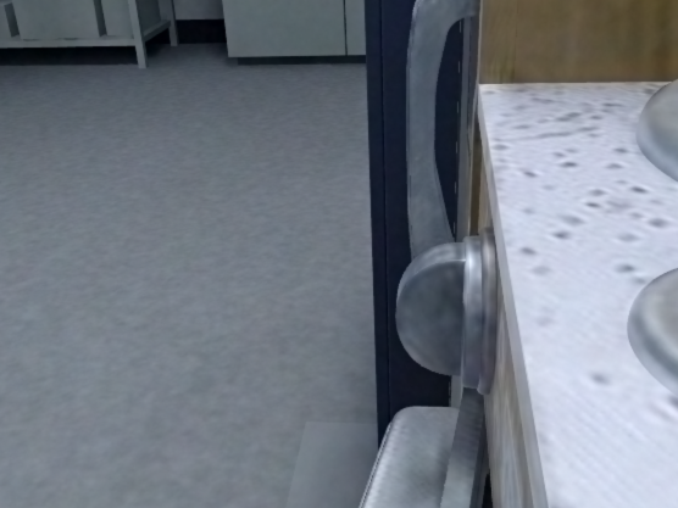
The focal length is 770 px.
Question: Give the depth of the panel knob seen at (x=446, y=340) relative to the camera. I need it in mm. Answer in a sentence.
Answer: That's 255 mm.

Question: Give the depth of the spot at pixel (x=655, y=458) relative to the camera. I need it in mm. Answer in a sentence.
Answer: That's 112 mm.

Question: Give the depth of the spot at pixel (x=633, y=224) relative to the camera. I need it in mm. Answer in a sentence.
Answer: That's 181 mm.

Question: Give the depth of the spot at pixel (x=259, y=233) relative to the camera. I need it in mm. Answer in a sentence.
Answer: That's 1621 mm.

